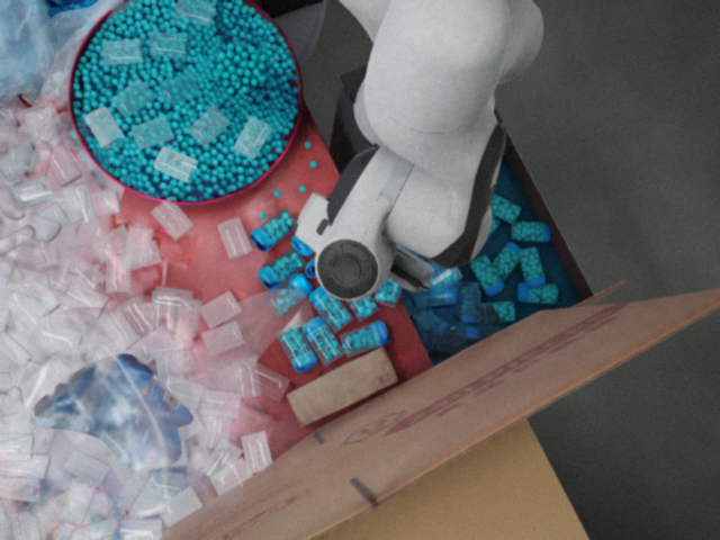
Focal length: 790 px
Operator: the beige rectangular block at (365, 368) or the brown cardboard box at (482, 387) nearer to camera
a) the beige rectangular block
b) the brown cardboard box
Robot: b)
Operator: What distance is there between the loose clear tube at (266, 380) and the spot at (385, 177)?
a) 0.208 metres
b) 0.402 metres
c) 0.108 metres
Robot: b)
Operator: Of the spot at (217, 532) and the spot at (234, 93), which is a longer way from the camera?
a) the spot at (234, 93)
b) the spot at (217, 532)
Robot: a)
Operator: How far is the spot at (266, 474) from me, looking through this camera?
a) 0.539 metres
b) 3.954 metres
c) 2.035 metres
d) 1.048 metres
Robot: d)
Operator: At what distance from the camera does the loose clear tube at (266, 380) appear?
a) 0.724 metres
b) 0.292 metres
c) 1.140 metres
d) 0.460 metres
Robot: c)
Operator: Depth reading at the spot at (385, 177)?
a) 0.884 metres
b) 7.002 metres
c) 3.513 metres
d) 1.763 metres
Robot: a)
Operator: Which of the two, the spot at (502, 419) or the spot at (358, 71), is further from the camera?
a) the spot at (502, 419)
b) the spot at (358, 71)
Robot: b)
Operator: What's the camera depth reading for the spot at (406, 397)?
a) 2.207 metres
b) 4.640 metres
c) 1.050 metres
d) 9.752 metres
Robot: c)
